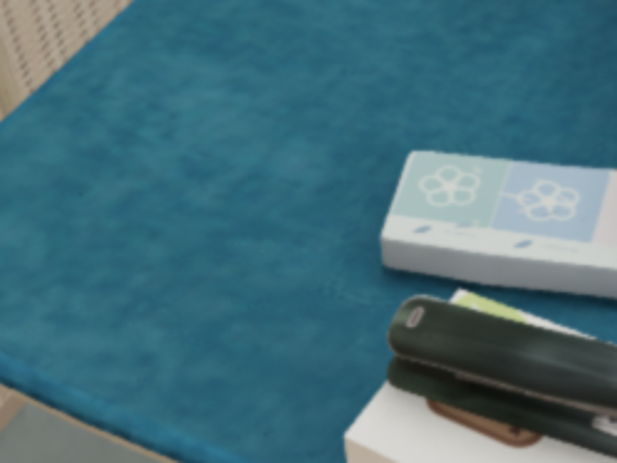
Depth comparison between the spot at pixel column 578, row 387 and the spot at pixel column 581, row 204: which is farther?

the spot at pixel column 581, row 204

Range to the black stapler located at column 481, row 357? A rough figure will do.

approximately 0.66 metres

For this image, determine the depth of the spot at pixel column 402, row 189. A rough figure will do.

approximately 0.86 metres

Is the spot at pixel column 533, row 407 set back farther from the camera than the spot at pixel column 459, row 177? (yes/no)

no

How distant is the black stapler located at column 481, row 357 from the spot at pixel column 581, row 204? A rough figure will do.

approximately 0.20 metres

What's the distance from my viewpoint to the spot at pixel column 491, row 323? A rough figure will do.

approximately 0.68 metres

